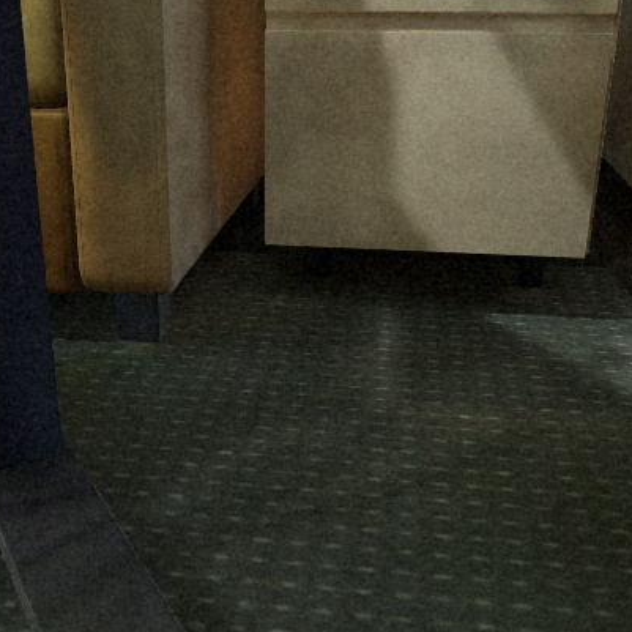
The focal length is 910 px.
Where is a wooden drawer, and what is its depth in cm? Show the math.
Position in the image: (355, 120)
Edge pixels: (264, 121), (601, 125)
Size in pixels = √((601 - 264)² + (125 - 121)²) = 337 px
Real size ≈ 38.1 cm
Depth = focal length × real size / size in pixels = 910 × 38.1 / 337 = 102.9 cm
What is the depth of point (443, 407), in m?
0.906
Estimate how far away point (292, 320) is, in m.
1.123
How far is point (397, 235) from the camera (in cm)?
109.7
